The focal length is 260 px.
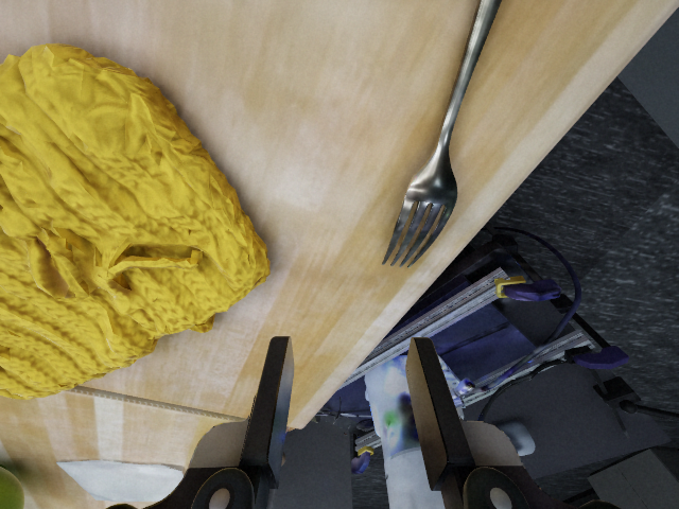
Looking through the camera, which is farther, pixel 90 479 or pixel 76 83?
pixel 90 479

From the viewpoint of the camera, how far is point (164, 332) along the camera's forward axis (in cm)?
16.9

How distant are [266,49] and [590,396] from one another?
37.23 inches

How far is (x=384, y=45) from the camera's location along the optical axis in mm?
110

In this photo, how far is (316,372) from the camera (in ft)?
0.805

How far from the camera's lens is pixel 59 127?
10.6 centimetres

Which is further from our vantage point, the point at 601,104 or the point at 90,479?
the point at 601,104

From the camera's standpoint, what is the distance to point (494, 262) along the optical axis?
0.417 m

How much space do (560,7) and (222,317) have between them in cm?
25.3

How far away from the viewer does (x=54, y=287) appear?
0.147 m

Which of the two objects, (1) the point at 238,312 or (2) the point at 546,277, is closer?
(1) the point at 238,312

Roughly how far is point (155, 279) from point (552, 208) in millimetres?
1565

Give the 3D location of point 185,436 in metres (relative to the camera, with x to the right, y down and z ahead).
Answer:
(-0.187, 0.220, 0.314)

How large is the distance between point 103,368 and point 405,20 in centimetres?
28.6

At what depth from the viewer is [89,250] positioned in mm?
140

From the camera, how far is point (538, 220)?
49.52 inches

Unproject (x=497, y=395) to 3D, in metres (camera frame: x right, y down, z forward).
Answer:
(0.283, 0.252, 0.465)
